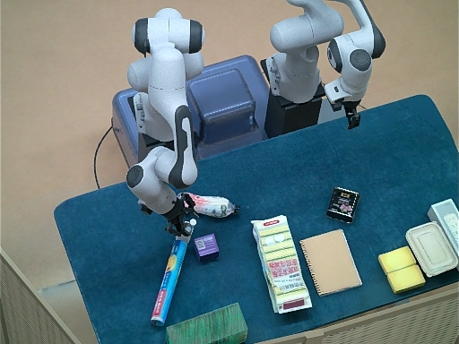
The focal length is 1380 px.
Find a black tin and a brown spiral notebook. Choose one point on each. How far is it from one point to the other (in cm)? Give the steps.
Black tin: at (350, 199), depth ≈ 461.6 cm
Brown spiral notebook: at (332, 277), depth ≈ 450.5 cm
Gap across the image ≈ 26.3 cm
Depth gap = 461.6 - 450.5 = 11.1 cm
Straight-line distance = √(gap across the image² + depth gap²) = √(26.3² + 11.1²) = 28.5 cm
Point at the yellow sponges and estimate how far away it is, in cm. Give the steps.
Pixel: (387, 262)
Opposite edges: (381, 266), (412, 253)
Size in pixels = √((412 - 381)² + (266 - 253)²) = 34 px
Real size ≈ 11.4 cm
Depth = focal length × real size / size in pixels = 1380 × 11.4 / 34 = 462.7 cm
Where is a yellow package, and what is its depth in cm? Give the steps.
Pixel: (277, 250)
Opposite edges: (262, 268), (298, 259)
Size in pixels = √((298 - 262)² + (268 - 259)²) = 37 px
Real size ≈ 12.0 cm
Depth = focal length × real size / size in pixels = 1380 × 12.0 / 37 = 447.6 cm
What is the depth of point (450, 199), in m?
4.625
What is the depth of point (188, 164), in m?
4.137
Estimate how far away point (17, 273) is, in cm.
338.6
